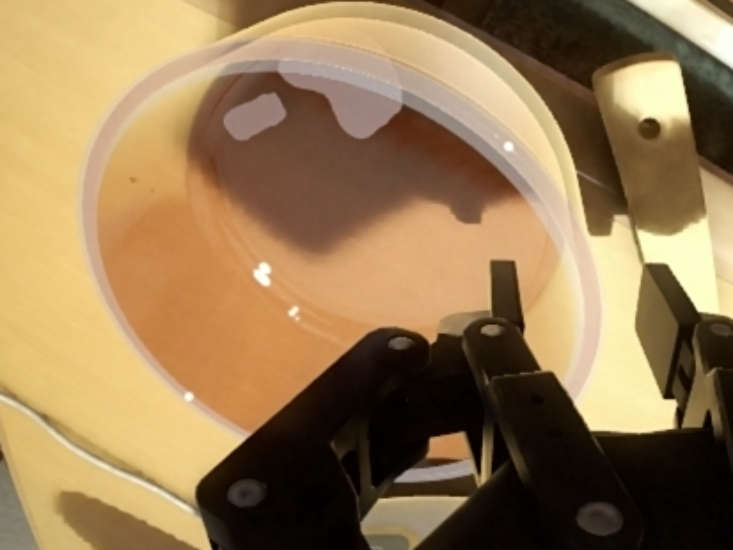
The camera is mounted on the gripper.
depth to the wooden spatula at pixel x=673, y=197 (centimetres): 17.4
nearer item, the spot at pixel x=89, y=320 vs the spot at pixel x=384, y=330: spot at pixel x=384, y=330
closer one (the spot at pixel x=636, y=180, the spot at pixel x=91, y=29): spot at pixel x=636, y=180
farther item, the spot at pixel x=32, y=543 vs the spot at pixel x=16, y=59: spot at pixel x=32, y=543
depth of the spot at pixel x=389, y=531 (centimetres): 27.8
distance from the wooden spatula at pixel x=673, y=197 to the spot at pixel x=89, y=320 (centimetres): 28.9
